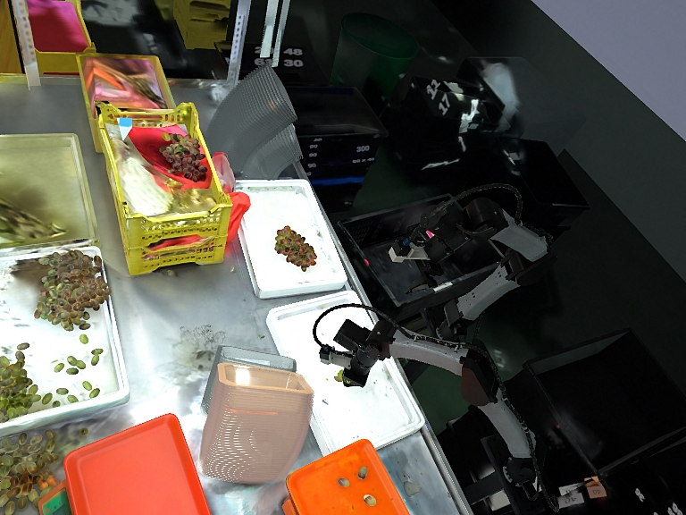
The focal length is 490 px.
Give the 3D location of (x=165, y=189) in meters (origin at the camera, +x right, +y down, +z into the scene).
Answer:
(-0.515, -0.199, 1.424)

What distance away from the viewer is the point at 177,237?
1371mm

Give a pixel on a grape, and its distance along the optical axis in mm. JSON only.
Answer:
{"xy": [19, 492], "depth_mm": 1006}

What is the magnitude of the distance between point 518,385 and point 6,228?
167.6 centimetres

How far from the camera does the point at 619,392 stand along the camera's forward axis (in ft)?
6.437

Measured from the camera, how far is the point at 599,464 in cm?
172.0

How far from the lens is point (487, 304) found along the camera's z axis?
53.14 inches

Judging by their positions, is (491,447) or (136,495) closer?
(136,495)

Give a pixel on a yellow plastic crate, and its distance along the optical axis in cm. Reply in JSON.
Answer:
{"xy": [221, 224], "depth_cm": 140.9}

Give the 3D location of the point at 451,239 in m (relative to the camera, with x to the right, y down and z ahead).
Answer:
(0.245, -0.041, 1.106)

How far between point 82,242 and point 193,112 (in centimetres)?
51.6

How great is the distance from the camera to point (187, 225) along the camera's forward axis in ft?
4.430

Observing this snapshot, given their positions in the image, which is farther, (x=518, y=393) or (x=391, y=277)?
(x=391, y=277)

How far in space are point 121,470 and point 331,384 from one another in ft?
1.886

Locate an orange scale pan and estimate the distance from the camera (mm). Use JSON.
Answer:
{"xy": [308, 493], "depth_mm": 1091}

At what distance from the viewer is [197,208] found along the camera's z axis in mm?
1419

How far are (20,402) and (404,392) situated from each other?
951 millimetres

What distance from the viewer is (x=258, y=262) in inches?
61.91

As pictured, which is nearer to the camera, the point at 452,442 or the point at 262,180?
the point at 262,180

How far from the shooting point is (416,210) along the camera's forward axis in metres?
2.044
